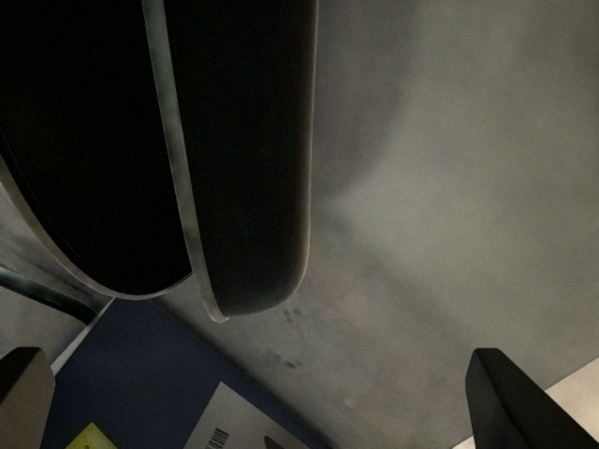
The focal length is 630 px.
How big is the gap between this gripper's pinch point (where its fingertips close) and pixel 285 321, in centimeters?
16.3

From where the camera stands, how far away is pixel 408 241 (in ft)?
0.700

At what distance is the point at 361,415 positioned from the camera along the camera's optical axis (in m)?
0.288

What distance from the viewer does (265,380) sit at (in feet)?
0.997

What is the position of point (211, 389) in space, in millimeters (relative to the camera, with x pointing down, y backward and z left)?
(75, -287, 40)

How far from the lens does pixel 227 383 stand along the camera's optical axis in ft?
0.964

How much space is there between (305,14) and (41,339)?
320 millimetres

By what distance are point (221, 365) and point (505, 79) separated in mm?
190

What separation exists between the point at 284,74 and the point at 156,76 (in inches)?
0.99

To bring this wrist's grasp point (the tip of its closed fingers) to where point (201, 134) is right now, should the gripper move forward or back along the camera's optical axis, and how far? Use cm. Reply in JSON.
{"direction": "forward", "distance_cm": 2.6}

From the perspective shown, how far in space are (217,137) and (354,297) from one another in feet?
0.406

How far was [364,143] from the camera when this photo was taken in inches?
7.74

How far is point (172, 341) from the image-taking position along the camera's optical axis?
0.288 metres

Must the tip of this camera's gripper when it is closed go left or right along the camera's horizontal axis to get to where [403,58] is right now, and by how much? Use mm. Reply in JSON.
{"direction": "right", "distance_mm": 36}

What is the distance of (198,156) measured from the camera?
0.448ft

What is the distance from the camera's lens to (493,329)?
0.221 meters

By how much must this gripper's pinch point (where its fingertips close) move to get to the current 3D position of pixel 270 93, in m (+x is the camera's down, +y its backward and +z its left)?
(-0.049, -0.022, -0.001)

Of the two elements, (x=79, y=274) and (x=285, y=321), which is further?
(x=285, y=321)

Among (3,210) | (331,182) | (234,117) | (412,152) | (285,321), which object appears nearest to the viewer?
(234,117)

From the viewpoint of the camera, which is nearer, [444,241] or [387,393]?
[444,241]

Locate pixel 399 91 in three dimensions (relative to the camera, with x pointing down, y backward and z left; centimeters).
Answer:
(-3.8, -18.1, -2.9)

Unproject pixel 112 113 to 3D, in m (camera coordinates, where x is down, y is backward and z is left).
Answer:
(-0.036, -0.207, 0.061)

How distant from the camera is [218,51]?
123 mm

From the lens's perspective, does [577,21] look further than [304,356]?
No

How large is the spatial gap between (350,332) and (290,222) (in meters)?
0.112

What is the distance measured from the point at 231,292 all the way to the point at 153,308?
0.425ft

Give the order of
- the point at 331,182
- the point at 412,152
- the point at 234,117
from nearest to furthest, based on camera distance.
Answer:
the point at 234,117, the point at 412,152, the point at 331,182
